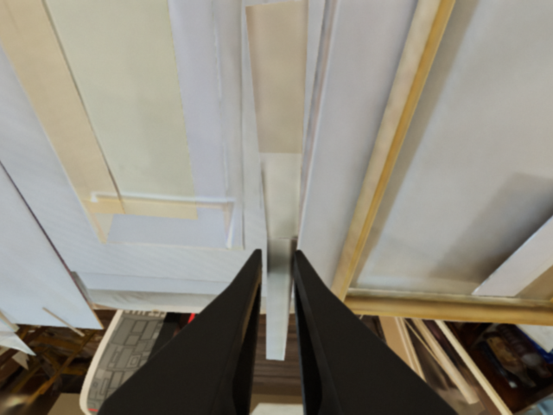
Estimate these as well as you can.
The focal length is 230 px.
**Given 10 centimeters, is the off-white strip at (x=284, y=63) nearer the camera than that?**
yep

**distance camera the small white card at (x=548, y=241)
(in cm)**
15.4 centimeters

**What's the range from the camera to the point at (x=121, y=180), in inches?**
5.8 inches

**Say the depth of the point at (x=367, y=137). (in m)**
0.132 meters

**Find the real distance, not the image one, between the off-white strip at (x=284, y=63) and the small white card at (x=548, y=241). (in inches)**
8.3 inches

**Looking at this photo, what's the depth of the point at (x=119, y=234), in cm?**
17.4 centimeters

